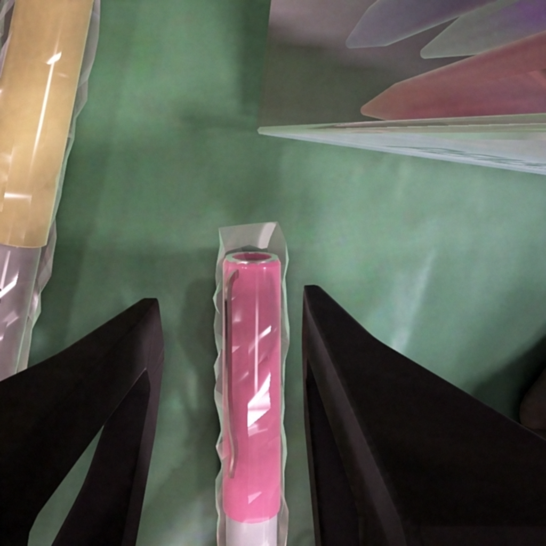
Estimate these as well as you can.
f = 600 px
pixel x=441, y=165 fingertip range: 0.061 metres
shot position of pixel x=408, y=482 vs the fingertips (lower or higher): lower
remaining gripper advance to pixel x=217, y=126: 0.025 metres
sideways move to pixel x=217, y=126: left: 0.003 metres
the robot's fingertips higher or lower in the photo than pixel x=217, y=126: lower
